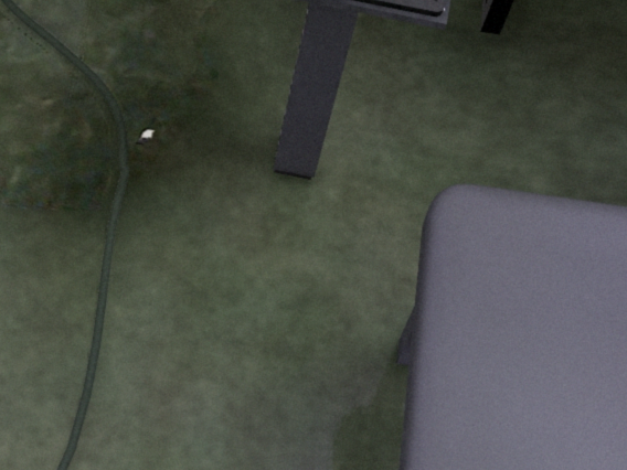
the spot at pixel 423,353 depth (feet) ... 6.2
camera-to-spot at pixel 533,319 distance (feet) ... 6.2
the spot at pixel 480,398 distance from lens (feet) ... 6.1
the spot at pixel 98,87 distance from the spot at pixel 533,319 (feet) ... 2.4
point-to-point distance the spot at pixel 427,313–the spot at pixel 480,398 (feet) ... 0.3
depth reading for the spot at pixel 427,313 (feet) ... 6.2
